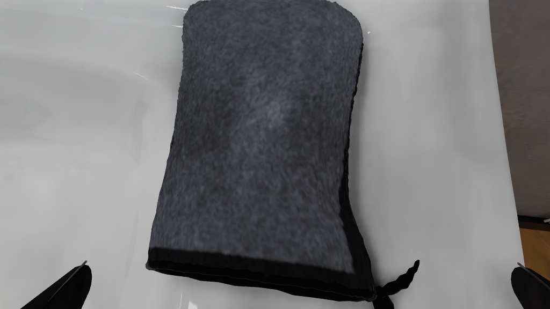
How much farther the point at x=33, y=222 is than the point at x=248, y=26 from the camera: 4.3 in.
How much farther the point at x=127, y=126 is than the gray cloth at x=291, y=188 from the camera: 4.2 in.
How much farther the point at x=103, y=207 is than the point at x=433, y=166 from the camera: 4.6 in.
How much farther the point at x=112, y=257 is than the point at x=257, y=233 from the camera: 4.5 in.
Taking depth into account, the gray cloth at x=291, y=188 and the point at x=33, y=222 are 10.2 in apart.
The distance separating the point at x=248, y=26 and the point at x=433, y=166 is roughly 4.4 in.
